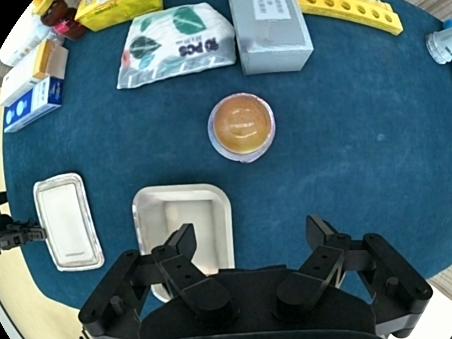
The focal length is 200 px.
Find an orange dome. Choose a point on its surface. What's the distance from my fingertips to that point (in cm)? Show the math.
Where the fingertips would meet: pixel (250, 228), depth ≈ 15.1 cm
Orange dome: pixel (253, 125), depth ≈ 20.3 cm
Ahead = object depth - fingertip depth = 20.3 - 15.1 = 5.2 cm
Right of the fingertips ≈ 0.2 cm
Down from the fingertips ≈ -9.6 cm
Total distance = √(ahead² + right² + down²) = √(5.2² + 0.2² + (-9.6)²) = 10.9 cm
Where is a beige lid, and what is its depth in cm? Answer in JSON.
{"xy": [80, 252], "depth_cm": 24.8}
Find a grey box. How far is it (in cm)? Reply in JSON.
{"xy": [259, 31], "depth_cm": 17.9}
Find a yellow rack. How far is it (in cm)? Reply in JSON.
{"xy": [355, 4], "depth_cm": 20.9}
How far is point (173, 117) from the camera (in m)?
0.249
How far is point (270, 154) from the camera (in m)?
0.265
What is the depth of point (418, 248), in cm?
31.5
